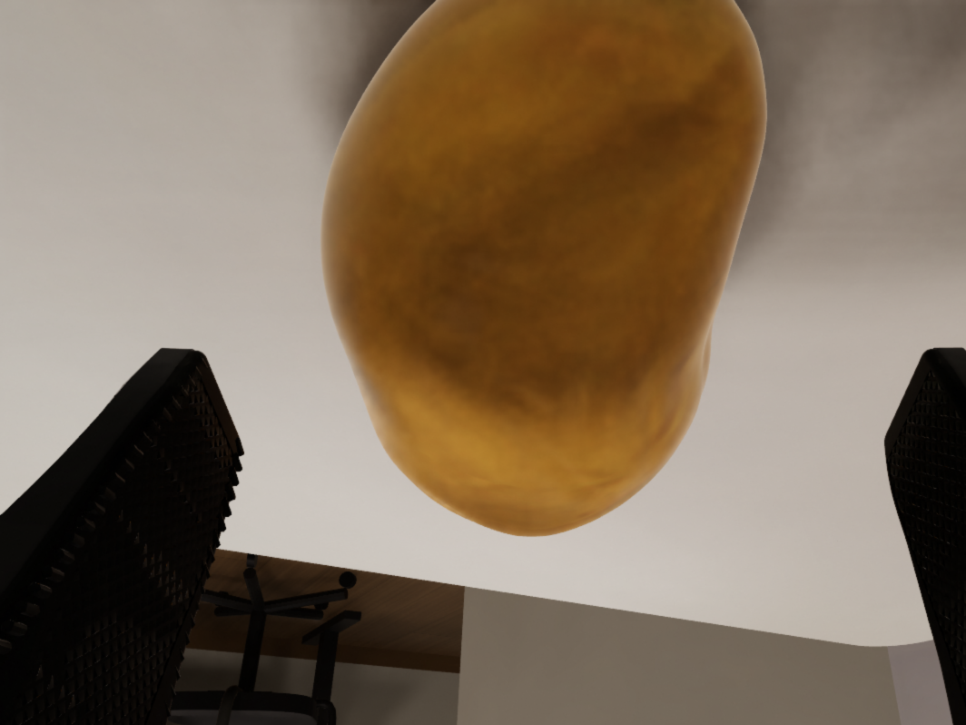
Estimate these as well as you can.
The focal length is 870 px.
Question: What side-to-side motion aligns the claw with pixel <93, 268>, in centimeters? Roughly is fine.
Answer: Probably 10cm left.

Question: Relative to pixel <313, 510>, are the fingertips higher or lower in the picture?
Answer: In the picture, the fingertips appear higher than pixel <313, 510>.

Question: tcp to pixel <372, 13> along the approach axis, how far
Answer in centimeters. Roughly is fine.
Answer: Roughly 3cm.

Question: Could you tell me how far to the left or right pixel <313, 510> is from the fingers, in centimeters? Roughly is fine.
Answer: Probably 9cm left.

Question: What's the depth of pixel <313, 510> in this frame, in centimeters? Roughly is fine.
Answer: That's 30cm.

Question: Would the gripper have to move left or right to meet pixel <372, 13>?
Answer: Left, I think.

